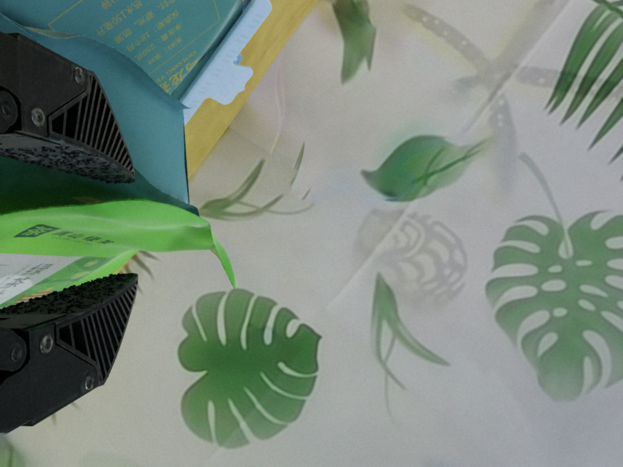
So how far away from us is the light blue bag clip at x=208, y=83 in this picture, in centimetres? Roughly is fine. 40 centimetres
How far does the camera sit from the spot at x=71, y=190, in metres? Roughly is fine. 0.23 metres
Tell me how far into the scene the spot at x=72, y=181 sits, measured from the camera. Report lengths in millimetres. 224 millimetres
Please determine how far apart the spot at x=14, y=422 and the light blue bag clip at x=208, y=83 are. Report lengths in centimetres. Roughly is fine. 33 centimetres
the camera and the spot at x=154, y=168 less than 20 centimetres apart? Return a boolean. false
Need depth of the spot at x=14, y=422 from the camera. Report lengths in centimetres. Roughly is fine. 12 centimetres
